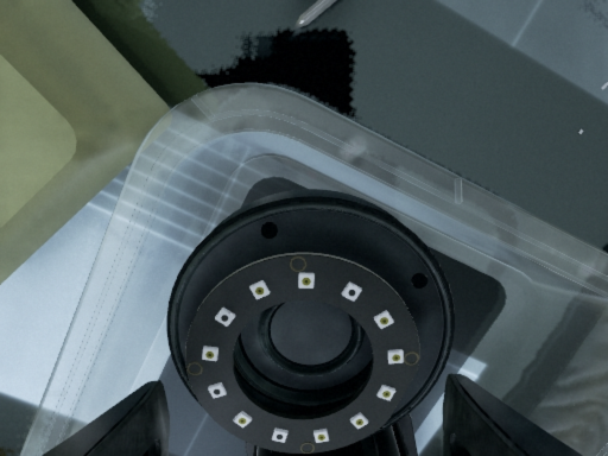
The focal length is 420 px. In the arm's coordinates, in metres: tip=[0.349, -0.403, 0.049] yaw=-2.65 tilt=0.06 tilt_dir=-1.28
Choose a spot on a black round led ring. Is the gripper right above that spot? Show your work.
Black round led ring: at (271, 431)
Going straight down, the gripper lands at: (301, 353)
Gap right in the picture: about -0.008 m
Gap up in the picture: about -0.017 m
Picture right, in the arm's axes = (cos(yaw), sin(yaw)) = (cos(-2.65), sin(-2.65)) = (-0.882, -0.472)
Picture up, in the arm's axes = (-sin(yaw), cos(yaw)) = (0.472, -0.882)
Move = gap right * picture right + gap up * picture up = -0.008 * (-0.882, -0.472) + (-0.017) * (0.472, -0.882) = (-0.001, 0.019) m
New position = tip + move = (0.349, -0.403) + (-0.001, 0.019) = (0.348, -0.384) m
Distance to move = sqrt((-0.001)^2 + 0.019^2) = 0.019 m
Lined up (within 0.02 m)? 0.019 < 0.02, so yes
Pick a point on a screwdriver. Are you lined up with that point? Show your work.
Screwdriver: at (325, 4)
Going straight down, the gripper lands at: (301, 353)
Gap right in the picture: about 0.008 m
Gap up in the picture: about 0.085 m
Picture right, in the arm's axes = (cos(yaw), sin(yaw)) = (cos(-2.65), sin(-2.65)) = (-0.882, -0.472)
Picture up, in the arm's axes = (-sin(yaw), cos(yaw)) = (0.472, -0.882)
Move = gap right * picture right + gap up * picture up = 0.008 * (-0.882, -0.472) + 0.085 * (0.472, -0.882) = (0.033, -0.079) m
New position = tip + move = (0.349, -0.403) + (0.033, -0.079) = (0.382, -0.482) m
Distance to move = sqrt(0.033^2 + (-0.079)^2) = 0.086 m
Lined up (within 0.02 m)? 0.086 >= 0.02, so no
